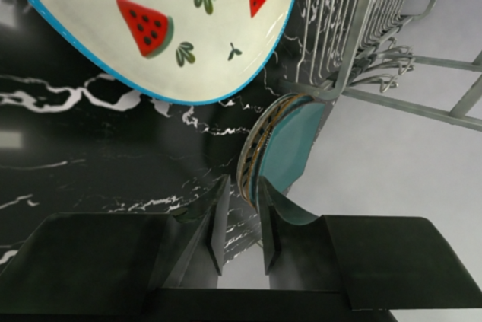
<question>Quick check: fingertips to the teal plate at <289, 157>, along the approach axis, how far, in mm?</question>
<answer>Roughly 149 millimeters.</answer>
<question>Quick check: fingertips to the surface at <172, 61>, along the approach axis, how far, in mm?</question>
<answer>Roughly 66 millimeters.</answer>
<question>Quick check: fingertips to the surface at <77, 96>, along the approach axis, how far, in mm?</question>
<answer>Roughly 31 millimeters.</answer>
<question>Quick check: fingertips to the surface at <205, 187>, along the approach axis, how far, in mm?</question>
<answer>Roughly 59 millimeters.</answer>
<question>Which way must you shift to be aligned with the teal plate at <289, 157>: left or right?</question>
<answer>Right, judging by the image.</answer>
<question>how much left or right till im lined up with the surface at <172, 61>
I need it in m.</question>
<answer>Best guess: 0.05 meters to the left.</answer>
